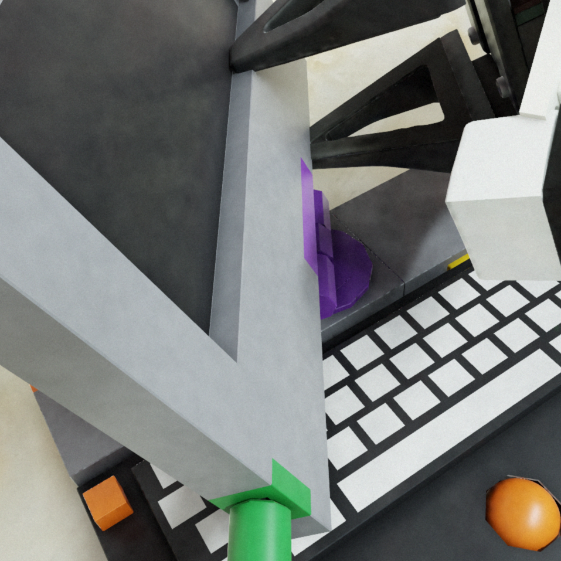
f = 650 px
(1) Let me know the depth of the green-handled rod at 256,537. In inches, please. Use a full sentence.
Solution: Looking through the camera, the green-handled rod at 256,537 is about 5.1 in away.
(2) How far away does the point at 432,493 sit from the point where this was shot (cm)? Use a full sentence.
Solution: The point at 432,493 is at a depth of 18.8 cm.
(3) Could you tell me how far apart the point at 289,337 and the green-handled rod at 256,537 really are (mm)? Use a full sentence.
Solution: Measured point to point, the point at 289,337 and the green-handled rod at 256,537 are 53 mm apart.
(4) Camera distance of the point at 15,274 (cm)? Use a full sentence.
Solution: The camera is separated from the point at 15,274 by 8.7 cm.
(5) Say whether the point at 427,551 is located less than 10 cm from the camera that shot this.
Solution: No.
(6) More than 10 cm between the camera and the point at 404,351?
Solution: Yes.
